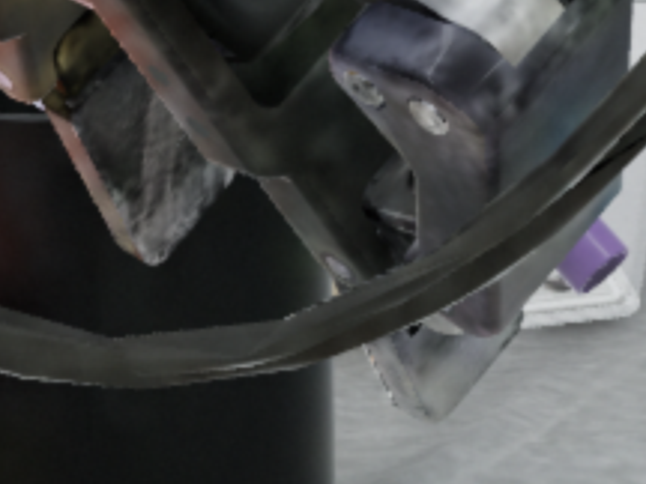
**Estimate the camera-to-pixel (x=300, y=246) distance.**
55.9 cm

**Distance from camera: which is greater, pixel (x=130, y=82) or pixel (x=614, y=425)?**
pixel (x=614, y=425)

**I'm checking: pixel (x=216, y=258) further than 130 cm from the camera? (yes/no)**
no

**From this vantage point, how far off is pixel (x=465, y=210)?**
36.8 cm

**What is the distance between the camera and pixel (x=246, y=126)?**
39.0 cm

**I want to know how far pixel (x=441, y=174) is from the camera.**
36.5 cm

